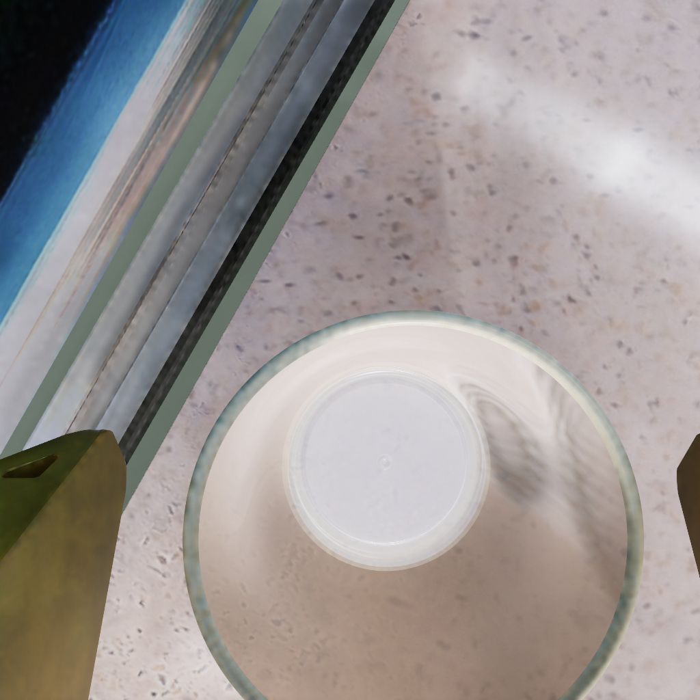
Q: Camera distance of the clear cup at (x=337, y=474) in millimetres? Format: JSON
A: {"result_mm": 172}
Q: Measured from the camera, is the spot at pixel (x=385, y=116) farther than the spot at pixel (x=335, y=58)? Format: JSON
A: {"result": false}
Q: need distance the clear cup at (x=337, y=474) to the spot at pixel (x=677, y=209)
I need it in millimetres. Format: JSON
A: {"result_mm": 122}
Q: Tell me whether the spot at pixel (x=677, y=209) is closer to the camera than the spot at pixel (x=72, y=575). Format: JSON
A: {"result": false}
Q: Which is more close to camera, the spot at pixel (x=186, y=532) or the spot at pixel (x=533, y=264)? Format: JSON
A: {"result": "spot at pixel (x=186, y=532)"}
